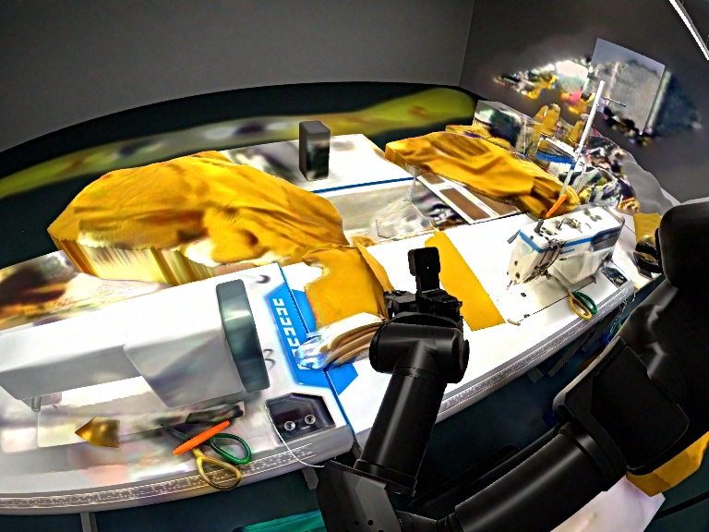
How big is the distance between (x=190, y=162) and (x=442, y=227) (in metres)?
1.016

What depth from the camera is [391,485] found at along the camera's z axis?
0.979ft

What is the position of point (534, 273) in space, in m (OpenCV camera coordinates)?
(0.477, 0.021, 0.819)

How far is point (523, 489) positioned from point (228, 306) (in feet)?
1.566

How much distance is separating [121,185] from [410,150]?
1.263 m

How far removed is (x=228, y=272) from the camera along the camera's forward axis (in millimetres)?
930

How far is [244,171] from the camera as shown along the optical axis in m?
1.084

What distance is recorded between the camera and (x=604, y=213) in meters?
0.907

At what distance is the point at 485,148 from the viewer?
151.2 centimetres

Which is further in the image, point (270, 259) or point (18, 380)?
point (270, 259)

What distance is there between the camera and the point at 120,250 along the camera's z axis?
0.919m

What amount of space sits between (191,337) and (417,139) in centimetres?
147.6

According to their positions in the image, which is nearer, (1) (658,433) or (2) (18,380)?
(1) (658,433)

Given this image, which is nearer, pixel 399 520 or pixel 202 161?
pixel 399 520

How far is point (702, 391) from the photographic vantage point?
0.216 m

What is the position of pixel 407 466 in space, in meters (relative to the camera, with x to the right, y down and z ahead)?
(0.061, 0.229, 0.339)

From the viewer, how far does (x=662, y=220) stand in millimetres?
328

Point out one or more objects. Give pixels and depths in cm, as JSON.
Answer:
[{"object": "scissors", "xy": [197, 448], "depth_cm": 51.9}, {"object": "white sewing machine", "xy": [542, 250], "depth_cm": 75.4}, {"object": "brown white box", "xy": [446, 199], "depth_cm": 128.9}]
